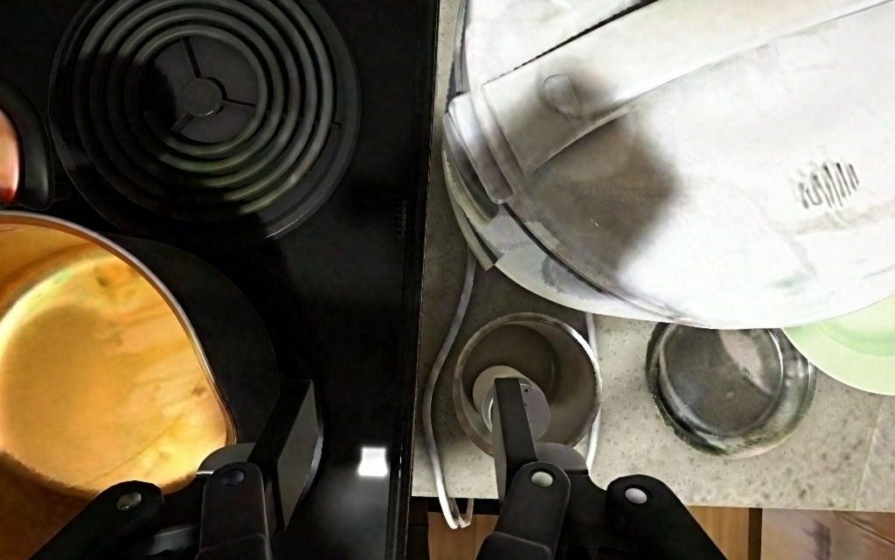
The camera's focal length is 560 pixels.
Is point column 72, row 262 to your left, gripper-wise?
yes

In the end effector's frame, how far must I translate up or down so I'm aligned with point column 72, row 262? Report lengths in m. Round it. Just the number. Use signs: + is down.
0.04

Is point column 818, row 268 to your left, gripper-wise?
no

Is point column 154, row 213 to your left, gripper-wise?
yes

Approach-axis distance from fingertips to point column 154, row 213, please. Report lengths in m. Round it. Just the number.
0.27

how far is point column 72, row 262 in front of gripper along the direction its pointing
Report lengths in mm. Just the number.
238

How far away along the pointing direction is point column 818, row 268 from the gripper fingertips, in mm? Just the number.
85

